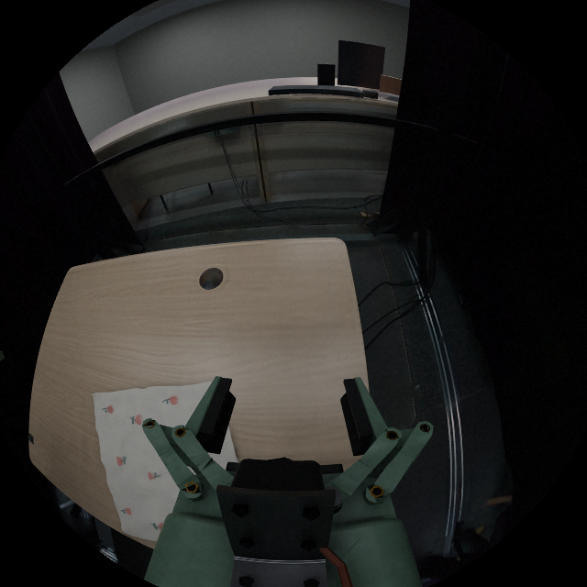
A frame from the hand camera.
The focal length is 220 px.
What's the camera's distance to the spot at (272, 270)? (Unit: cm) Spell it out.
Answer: thirty-nine centimetres
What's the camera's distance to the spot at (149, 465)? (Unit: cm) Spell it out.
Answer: twenty-two centimetres
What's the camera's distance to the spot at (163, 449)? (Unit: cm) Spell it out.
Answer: seven centimetres
